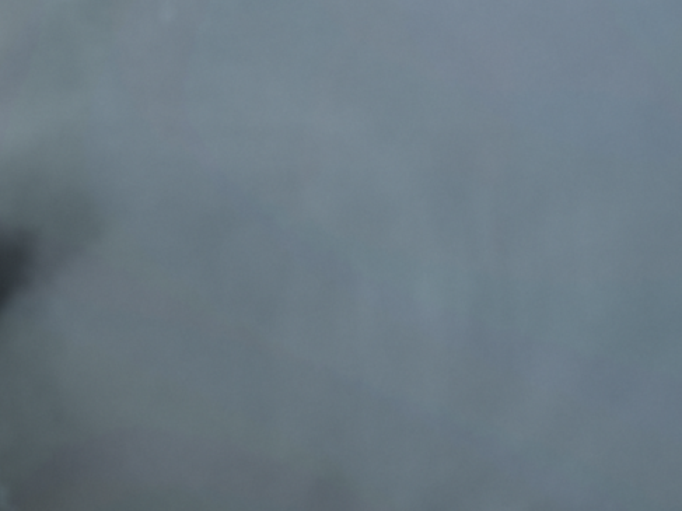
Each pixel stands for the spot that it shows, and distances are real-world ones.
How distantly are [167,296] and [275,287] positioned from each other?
0.057 ft

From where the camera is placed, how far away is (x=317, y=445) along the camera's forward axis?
7.17 inches

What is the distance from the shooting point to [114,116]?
0.662ft

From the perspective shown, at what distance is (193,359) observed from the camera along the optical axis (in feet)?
0.624

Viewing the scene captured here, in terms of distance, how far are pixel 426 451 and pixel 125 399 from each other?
0.153 feet

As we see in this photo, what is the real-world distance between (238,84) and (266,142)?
0.035 ft

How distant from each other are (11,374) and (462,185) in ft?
0.248

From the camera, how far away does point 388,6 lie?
0.191 meters

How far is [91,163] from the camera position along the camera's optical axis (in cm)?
20.1

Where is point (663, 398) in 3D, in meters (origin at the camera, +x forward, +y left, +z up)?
(0.169, -0.042, -0.019)

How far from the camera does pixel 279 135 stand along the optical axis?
0.193m

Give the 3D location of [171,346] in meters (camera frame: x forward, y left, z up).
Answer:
(0.192, 0.025, -0.014)

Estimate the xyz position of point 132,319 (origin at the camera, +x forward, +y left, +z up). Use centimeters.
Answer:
(19.4, 3.2, -1.0)

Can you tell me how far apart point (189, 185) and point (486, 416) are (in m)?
0.057

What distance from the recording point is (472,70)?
7.31 inches

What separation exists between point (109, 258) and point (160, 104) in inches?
0.99

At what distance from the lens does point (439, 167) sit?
7.26 inches

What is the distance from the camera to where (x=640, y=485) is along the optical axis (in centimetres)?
16.8
